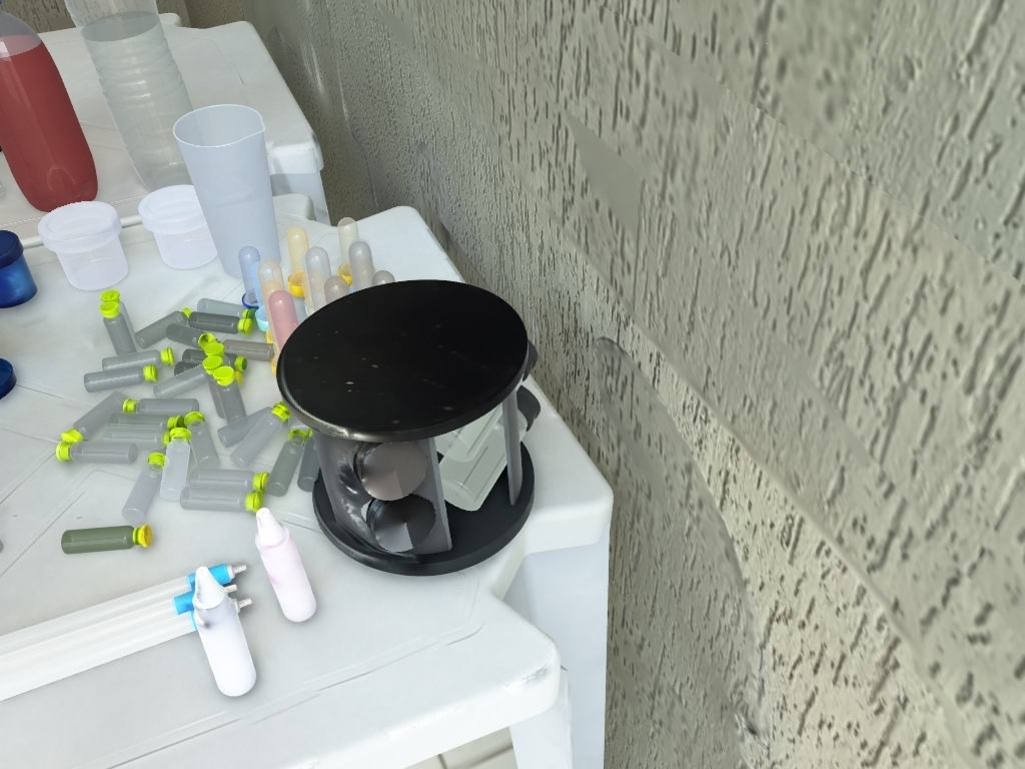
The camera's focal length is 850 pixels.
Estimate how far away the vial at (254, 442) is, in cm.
73.2
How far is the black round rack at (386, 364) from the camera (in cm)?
66.8
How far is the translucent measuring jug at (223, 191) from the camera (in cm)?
87.3
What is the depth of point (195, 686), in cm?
58.6
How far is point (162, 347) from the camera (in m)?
0.867
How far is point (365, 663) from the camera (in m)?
0.599
